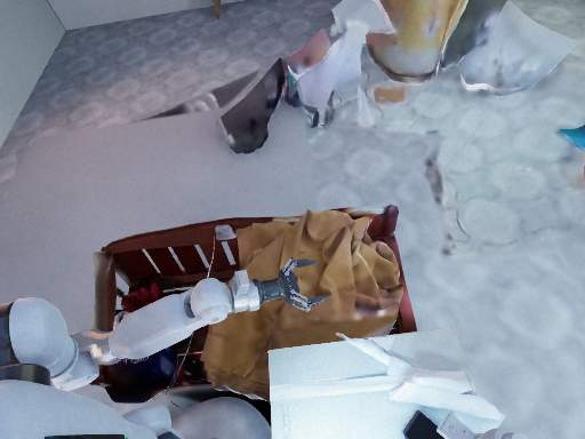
**I'd like the distance from the camera to the pale cloth at column 441, row 389. Use meters. Leave out the unit.**
0.92

**Tell me the distance from the camera to the pale strip at column 361, row 384. Use meters. Leave out the unit.**
0.95

**distance camera the spot at column 565, row 313
Use meters. Leave out the unit.**
1.66

**From this vantage point, how far off is the spot at column 234, row 306 (meters)? Leave out the unit.**
0.82

**I want to know how far the spot at column 139, row 237 is from the pale cloth at column 441, row 389. Use meters. Leave out the unit.**
1.18

